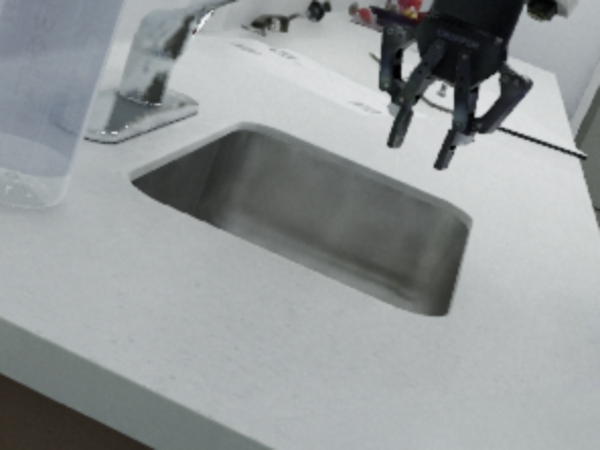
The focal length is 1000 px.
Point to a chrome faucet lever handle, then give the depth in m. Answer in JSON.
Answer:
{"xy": [175, 31], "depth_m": 0.876}

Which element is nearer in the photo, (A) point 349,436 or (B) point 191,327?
(A) point 349,436

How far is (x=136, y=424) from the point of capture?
48.3cm

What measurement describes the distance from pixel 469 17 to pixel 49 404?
1.591 ft

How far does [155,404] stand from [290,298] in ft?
0.607

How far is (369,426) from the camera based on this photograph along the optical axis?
1.724 feet

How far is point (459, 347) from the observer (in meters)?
0.679

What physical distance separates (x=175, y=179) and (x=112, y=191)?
0.240 metres

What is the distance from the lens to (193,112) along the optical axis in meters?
1.004

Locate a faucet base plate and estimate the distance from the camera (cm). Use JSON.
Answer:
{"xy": [106, 118], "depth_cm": 83.1}

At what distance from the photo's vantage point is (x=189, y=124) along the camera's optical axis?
0.967 metres

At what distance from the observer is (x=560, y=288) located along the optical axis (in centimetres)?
90.8

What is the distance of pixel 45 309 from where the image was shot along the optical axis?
0.512m

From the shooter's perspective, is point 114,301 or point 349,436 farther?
point 114,301

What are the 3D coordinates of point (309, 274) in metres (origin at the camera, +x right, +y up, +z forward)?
(0.006, -0.035, 0.702)

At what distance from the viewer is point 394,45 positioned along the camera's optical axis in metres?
0.871

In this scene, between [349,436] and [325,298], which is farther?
[325,298]

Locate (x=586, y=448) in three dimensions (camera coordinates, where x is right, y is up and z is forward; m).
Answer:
(0.170, -0.133, 0.602)

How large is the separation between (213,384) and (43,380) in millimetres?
84
